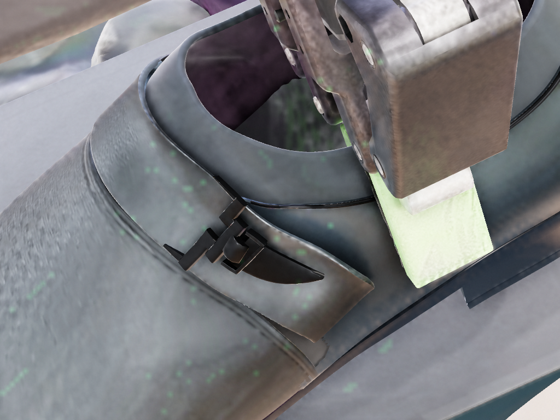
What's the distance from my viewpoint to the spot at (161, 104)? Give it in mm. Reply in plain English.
293 mm from the camera.

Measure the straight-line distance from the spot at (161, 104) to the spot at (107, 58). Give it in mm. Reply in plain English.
571 mm

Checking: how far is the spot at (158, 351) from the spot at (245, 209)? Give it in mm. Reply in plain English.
I get 49 mm.

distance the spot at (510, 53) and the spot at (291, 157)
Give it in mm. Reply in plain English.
82 mm or so.

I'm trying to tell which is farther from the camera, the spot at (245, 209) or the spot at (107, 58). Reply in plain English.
The spot at (107, 58) lies farther out.

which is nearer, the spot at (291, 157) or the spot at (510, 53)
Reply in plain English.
That would be the spot at (510, 53).

